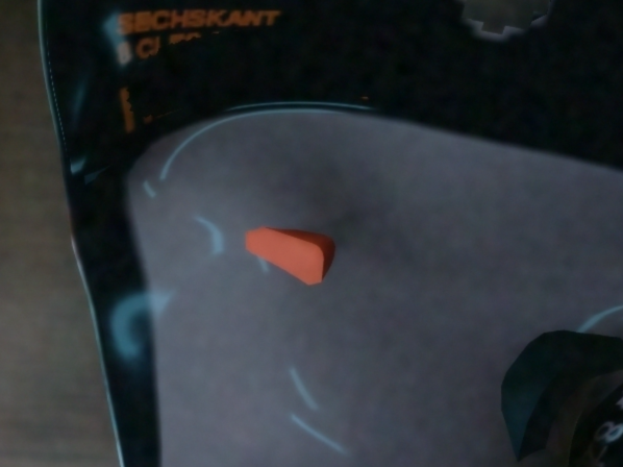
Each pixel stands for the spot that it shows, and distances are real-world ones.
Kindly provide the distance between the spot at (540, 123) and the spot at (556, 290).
1.6 centimetres
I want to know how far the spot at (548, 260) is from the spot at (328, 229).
2.0 centimetres
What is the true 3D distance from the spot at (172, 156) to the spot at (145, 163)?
0.3 centimetres
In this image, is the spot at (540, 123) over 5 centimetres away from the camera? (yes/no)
yes
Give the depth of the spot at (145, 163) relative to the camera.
9.5 centimetres
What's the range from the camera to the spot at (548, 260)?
9.6 centimetres
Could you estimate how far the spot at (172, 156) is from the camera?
9.6 centimetres
